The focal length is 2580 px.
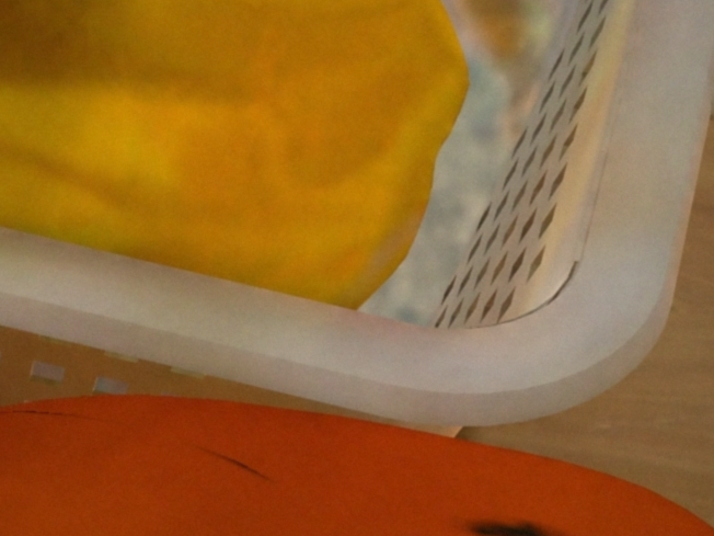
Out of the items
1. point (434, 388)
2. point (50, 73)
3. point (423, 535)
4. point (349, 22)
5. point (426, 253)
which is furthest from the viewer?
point (426, 253)

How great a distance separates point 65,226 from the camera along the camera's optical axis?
407 mm

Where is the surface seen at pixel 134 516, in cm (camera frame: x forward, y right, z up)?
(28.3, -2.4, -2.7)

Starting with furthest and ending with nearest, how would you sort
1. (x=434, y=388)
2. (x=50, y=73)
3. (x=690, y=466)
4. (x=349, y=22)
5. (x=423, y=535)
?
(x=690, y=466)
(x=349, y=22)
(x=50, y=73)
(x=434, y=388)
(x=423, y=535)

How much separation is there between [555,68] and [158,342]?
0.162 m

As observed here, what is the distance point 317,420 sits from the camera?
312mm

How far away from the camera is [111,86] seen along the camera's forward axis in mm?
413

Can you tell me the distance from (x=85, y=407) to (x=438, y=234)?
0.563 ft

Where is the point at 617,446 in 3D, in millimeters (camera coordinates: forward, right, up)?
(511, 51, -35)

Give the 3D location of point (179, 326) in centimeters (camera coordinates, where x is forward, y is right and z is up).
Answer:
(37.5, -2.6, -0.8)

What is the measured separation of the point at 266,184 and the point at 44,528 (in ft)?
0.481

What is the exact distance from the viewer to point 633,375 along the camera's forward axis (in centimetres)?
52.6

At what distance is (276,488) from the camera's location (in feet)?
0.967

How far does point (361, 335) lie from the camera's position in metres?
0.376

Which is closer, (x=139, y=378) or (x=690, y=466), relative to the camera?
(x=139, y=378)

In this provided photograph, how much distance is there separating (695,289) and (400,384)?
7.36 inches

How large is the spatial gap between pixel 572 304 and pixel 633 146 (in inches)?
1.56

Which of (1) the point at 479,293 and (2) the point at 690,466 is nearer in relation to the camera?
(1) the point at 479,293

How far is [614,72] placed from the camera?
43.7cm

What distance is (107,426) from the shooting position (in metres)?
0.302

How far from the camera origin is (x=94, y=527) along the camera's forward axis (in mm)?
280

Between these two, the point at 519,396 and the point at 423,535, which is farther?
the point at 519,396

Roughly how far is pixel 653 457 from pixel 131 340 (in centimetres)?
16.4
